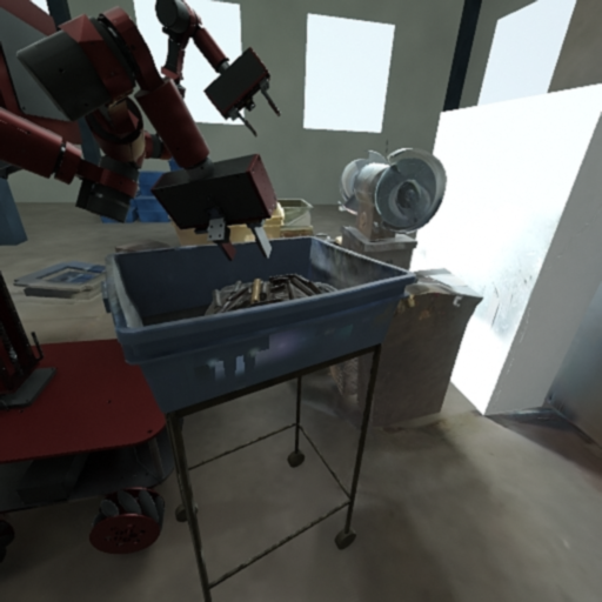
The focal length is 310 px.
Operator: Now find how far the grey grinder @ (410, 188) is from the blue bin @ (160, 288). Use centimetres. Just the number.
Robot: 84.5
Operator: Not the length, the width: how wide is the grey grinder @ (410, 188), in centimetres? Just the number.
Robot: 18.3
Operator: Looking at this photo, is the metal stand @ (191, 506) or the blue bin @ (160, 288) farther from where the picture was taken?
Robot: blue bin
